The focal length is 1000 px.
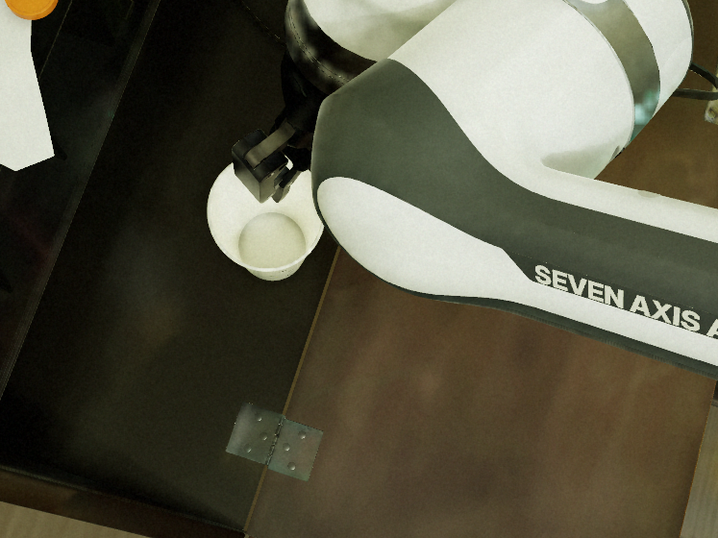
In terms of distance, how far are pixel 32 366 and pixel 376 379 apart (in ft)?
0.919

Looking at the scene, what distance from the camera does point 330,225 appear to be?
15.96 inches

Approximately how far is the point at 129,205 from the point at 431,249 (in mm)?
524

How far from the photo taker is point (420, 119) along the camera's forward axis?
0.361m

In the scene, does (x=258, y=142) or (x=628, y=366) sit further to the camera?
(x=628, y=366)

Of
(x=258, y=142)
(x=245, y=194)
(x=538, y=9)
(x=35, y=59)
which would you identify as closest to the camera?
(x=538, y=9)

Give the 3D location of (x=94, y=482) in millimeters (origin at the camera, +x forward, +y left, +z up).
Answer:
(781, 206, -166)

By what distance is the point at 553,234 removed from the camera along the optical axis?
336mm

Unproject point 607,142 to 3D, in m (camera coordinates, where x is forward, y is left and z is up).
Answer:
(0.404, -0.100, 0.051)

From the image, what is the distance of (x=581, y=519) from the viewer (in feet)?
2.672

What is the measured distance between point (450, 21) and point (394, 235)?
3.61 inches

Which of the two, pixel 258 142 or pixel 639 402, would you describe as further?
pixel 639 402

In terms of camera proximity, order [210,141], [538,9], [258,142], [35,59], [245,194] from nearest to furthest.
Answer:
[538,9] → [258,142] → [35,59] → [245,194] → [210,141]

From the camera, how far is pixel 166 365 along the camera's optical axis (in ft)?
2.684

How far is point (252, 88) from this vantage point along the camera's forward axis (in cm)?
87.0

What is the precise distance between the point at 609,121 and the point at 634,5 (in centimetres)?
4.8

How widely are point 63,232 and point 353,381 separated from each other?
27.1cm

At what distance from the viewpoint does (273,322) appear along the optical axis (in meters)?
0.830

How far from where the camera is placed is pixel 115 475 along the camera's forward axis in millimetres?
799

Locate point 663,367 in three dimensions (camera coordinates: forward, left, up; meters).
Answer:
(0.844, -0.254, -0.082)

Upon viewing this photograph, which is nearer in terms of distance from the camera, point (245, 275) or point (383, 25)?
point (383, 25)

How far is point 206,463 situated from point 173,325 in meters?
0.115

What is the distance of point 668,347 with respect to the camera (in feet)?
1.126
